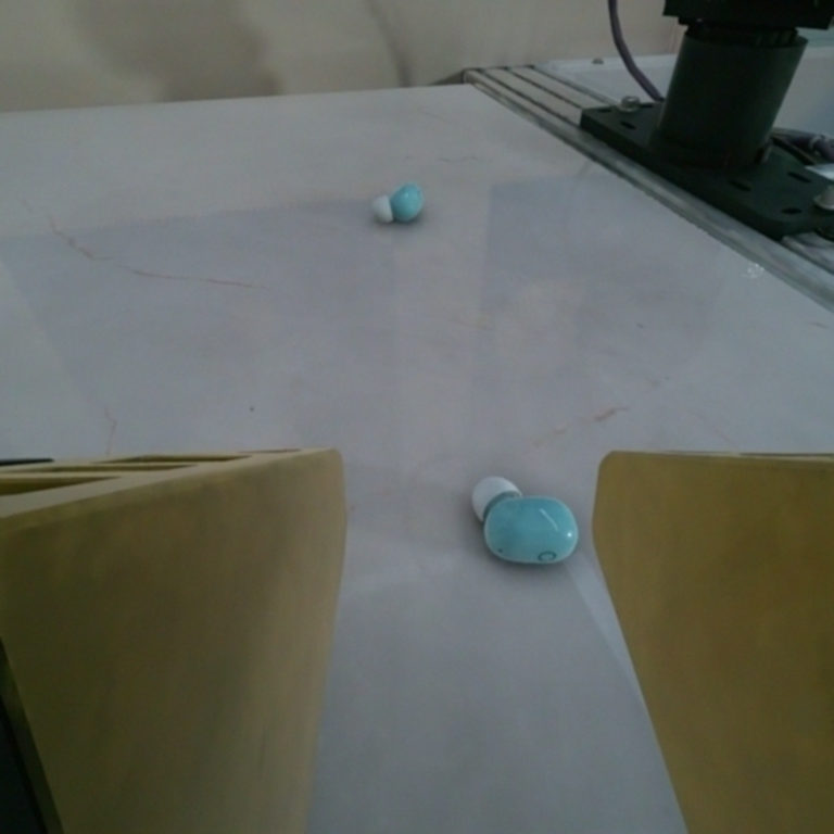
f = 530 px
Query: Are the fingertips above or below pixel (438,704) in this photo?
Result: Above
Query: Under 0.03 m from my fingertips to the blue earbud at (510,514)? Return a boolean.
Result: False
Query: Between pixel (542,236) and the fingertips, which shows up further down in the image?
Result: The fingertips
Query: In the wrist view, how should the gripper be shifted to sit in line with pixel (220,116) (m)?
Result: left: 0.160 / up: 0.122
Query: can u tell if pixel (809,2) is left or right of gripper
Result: right
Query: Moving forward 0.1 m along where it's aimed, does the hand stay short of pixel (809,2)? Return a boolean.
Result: True
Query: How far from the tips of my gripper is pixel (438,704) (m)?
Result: 0.055
